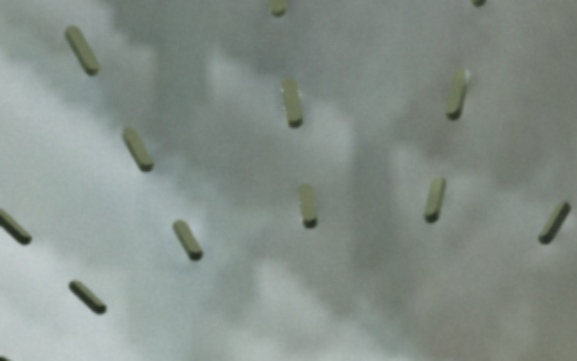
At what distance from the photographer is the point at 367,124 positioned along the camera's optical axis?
0.117 m

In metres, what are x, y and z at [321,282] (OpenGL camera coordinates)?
(0.004, -0.013, -0.126)

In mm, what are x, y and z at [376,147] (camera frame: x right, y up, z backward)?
(10, 4, -118)

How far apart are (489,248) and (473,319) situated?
1.0cm

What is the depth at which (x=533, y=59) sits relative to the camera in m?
0.115

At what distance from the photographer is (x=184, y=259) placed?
4.85 inches

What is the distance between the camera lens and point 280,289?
0.413 feet

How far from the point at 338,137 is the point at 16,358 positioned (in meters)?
0.051

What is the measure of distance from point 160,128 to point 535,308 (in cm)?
5.3

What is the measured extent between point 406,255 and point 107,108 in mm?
41

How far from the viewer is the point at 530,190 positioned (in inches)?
4.80

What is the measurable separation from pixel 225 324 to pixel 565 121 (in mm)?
48

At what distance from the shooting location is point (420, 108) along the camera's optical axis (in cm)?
11.6

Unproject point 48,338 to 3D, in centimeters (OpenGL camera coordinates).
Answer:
(-3.1, -2.0, -12.7)

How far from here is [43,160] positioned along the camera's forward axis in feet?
0.381

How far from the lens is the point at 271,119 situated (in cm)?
11.6

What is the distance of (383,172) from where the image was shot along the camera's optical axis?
120 millimetres
